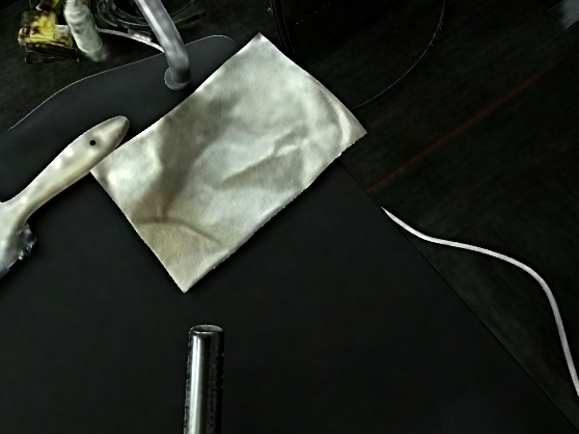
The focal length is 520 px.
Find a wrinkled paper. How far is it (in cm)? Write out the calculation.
Pixel: (288, 117)
Endpoints: (137, 231), (318, 82)
Span in pixels = sqrt((318 - 137)**2 + (231 - 82)**2) = 234 px
True span ~ 15.7 cm
Distance = focal length * true span / span in pixels = 520 * 15.7 / 234 = 34.9 cm
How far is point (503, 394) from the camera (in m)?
0.30
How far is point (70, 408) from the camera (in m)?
0.31
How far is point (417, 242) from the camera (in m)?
1.04
